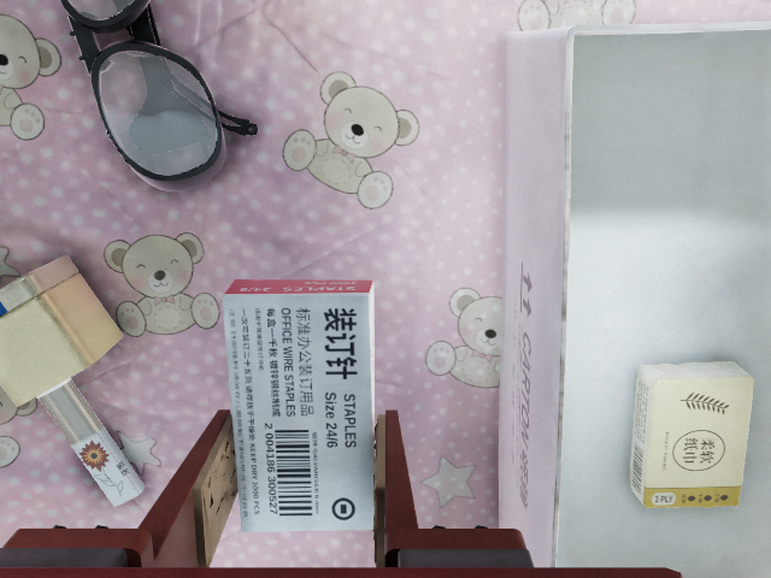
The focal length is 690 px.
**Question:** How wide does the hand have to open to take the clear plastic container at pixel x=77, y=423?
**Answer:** Approximately 2.0 cm

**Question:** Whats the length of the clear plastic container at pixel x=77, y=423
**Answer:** Approximately 7.4 cm

